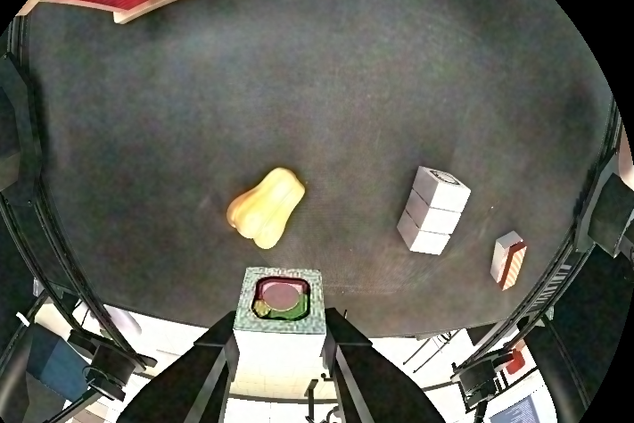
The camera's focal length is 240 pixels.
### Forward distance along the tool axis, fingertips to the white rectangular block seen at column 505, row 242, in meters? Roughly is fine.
The along-axis distance from the fingertips to the white rectangular block seen at column 505, row 242 works out to 0.10 m.

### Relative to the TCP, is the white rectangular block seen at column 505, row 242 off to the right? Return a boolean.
True

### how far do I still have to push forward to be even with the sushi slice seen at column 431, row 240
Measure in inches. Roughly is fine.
Measured along the approach axis, the fingertips are short of the sushi slice seen at column 431, row 240 by 3 in.

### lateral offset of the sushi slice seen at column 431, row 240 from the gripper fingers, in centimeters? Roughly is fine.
The left-right offset of the sushi slice seen at column 431, row 240 with respect to the end effector is 13 cm right.

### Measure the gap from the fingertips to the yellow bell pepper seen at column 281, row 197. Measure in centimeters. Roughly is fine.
From the end effector fingertips to the yellow bell pepper seen at column 281, row 197 it is 8 cm.

